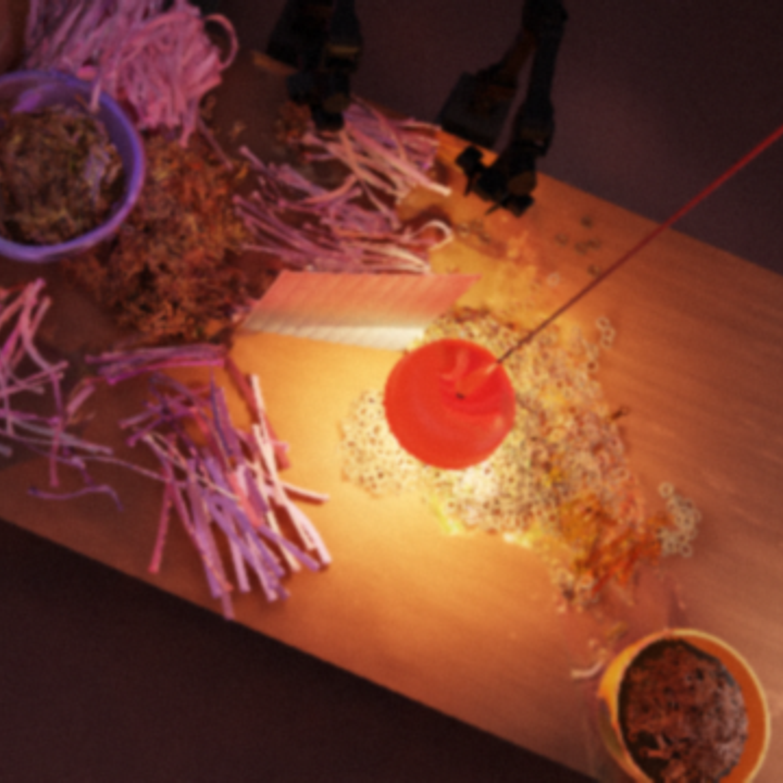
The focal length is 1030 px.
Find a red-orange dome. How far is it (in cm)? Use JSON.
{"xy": [427, 388], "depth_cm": 198.0}
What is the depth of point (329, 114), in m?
2.173
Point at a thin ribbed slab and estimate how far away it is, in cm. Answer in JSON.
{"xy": [309, 307], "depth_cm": 202.1}
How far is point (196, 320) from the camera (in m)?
2.185
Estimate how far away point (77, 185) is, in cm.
214.7
